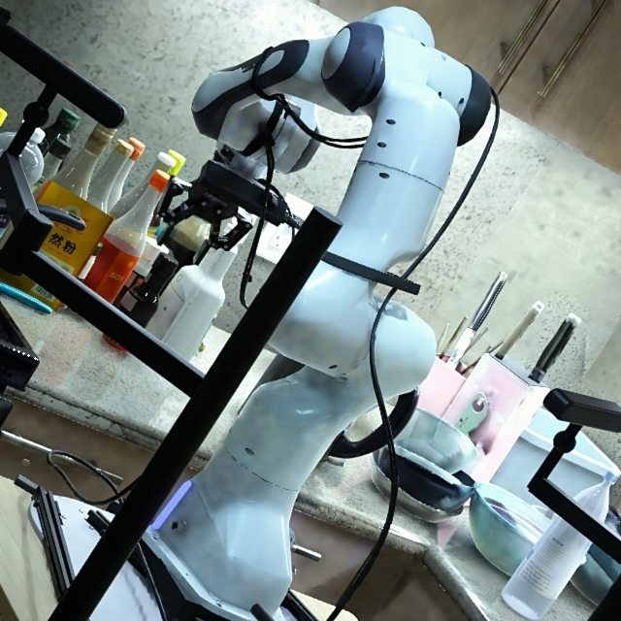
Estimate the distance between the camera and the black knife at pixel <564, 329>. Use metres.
3.73

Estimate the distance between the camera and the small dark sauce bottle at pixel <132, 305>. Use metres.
3.40

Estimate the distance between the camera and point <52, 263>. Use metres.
2.39

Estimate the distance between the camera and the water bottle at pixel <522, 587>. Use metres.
3.40

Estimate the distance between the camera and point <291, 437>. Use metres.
2.73

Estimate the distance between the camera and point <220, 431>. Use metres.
3.36

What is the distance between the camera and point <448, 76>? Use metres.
2.82

